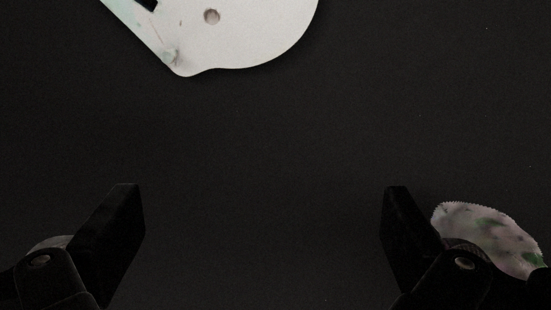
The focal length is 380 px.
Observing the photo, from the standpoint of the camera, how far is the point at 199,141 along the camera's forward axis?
388 millimetres

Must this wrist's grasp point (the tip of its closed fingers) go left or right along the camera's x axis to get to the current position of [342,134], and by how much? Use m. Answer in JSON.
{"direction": "right", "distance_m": 0.073}

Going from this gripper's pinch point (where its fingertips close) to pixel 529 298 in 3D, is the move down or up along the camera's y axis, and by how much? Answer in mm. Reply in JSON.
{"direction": "down", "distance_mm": 19}

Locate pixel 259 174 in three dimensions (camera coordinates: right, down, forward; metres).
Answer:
(-0.018, 0.021, 0.404)

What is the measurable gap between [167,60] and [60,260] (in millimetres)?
248

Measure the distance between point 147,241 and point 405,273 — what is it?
387 millimetres

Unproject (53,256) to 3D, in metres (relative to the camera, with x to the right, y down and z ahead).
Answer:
(-0.056, 0.026, 0.095)

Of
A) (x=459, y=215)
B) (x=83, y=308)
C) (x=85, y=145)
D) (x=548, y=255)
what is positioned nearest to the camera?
(x=83, y=308)

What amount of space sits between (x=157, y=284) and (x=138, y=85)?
250 mm

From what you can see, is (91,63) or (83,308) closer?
(83,308)

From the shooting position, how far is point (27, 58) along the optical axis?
1.161ft

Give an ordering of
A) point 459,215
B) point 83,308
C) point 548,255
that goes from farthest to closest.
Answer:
point 548,255 → point 459,215 → point 83,308

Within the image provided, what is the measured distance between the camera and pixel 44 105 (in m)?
0.373

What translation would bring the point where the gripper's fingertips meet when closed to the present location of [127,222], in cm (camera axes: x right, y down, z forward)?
(-4.2, 0.8, -2.6)

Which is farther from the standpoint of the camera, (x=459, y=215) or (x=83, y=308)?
(x=459, y=215)

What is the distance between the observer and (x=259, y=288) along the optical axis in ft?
1.542

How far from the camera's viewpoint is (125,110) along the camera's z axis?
37.5 cm

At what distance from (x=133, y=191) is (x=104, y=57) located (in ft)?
0.896

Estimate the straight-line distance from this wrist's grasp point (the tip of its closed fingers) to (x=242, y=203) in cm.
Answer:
27.7

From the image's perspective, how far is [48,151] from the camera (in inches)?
15.50

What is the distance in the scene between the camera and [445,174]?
15.86 inches

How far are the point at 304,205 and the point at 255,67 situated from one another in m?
0.162

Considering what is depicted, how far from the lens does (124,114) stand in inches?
14.82

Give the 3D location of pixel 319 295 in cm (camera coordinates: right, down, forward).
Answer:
(5.5, 17.7, 47.5)

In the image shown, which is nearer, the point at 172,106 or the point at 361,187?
the point at 172,106

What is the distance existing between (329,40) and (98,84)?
224 millimetres

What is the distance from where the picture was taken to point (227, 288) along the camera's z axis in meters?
0.471
